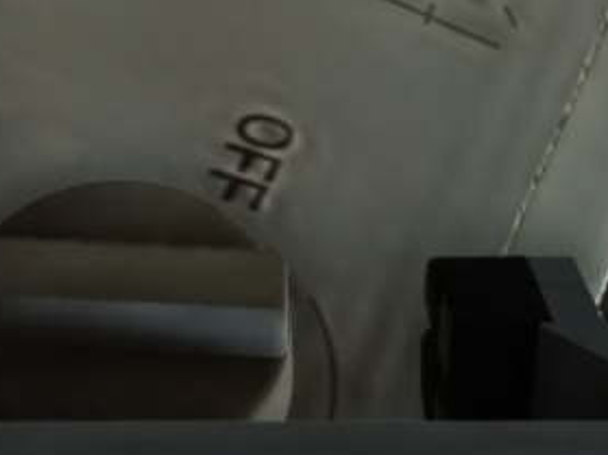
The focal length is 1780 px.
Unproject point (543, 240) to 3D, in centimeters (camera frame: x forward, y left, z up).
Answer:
(21.0, -2.8, -0.1)

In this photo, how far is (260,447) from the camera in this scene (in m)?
0.13

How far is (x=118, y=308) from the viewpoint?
0.18 metres

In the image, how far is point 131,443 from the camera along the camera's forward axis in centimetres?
13.0

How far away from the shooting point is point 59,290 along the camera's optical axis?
6.96 inches

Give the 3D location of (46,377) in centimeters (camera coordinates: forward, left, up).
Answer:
(18.1, 2.6, -1.5)

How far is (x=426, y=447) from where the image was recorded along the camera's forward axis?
0.428 ft

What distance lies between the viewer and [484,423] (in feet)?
0.45

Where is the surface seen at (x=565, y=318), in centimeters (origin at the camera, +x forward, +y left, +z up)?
(16.9, -2.4, -0.9)

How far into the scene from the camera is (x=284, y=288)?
0.587ft

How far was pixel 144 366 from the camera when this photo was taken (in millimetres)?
183

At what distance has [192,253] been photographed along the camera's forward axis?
0.591 feet
